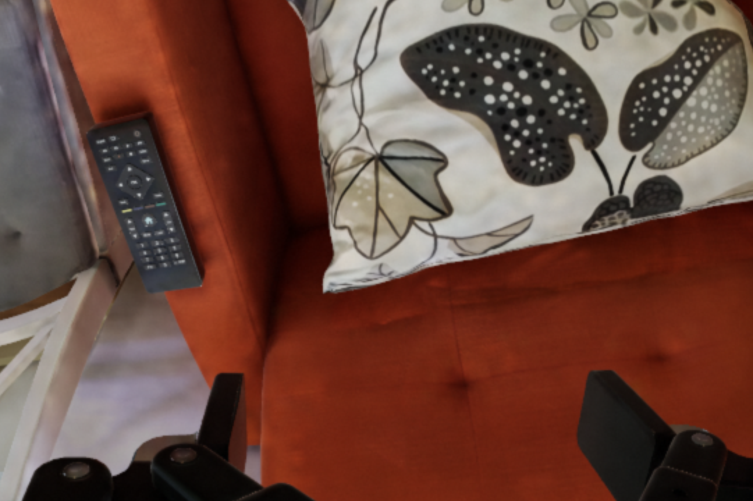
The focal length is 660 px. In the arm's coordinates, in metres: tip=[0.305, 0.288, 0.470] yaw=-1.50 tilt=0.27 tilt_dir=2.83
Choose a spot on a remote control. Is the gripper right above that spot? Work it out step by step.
Remote control: pixel (137, 150)
Going straight down, the gripper lands at: (391, 70)
Error right in the picture ≈ -0.197 m
Error up in the picture ≈ -0.058 m
Picture right, in the arm's axes = (cos(yaw), sin(yaw)) = (cos(-1.50), sin(-1.50)) = (0.071, -0.997)
Picture up, in the arm's axes = (-sin(yaw), cos(yaw)) = (0.997, 0.071)
Move = error right × picture right + error up × picture up = -0.197 × (0.071, -0.997) + (-0.058) × (0.997, 0.071) = (-0.072, 0.192) m
New position = tip + move = (0.305, 0.288) + (-0.072, 0.192) = (0.233, 0.480) m
Distance to move = √((-0.072)² + 0.192²) = 0.205 m
Lined up (within 0.02 m)? 0.205 ≥ 0.02, so no
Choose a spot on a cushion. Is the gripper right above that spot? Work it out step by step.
Cushion: pixel (576, 77)
Going straight down, the gripper lands at: (391, 70)
Error right in the picture ≈ 0.139 m
Error up in the picture ≈ 0.014 m
Picture right, in the arm's axes = (cos(yaw), sin(yaw)) = (cos(-1.50), sin(-1.50)) = (0.071, -0.997)
Picture up, in the arm's axes = (-sin(yaw), cos(yaw)) = (0.997, 0.071)
Move = error right × picture right + error up × picture up = 0.139 × (0.071, -0.997) + 0.014 × (0.997, 0.071) = (0.024, -0.138) m
New position = tip + move = (0.305, 0.288) + (0.024, -0.138) = (0.329, 0.150) m
Distance to move = √(0.024² + (-0.138)²) = 0.140 m
Lined up (within 0.02 m)? 0.140 ≥ 0.02, so no
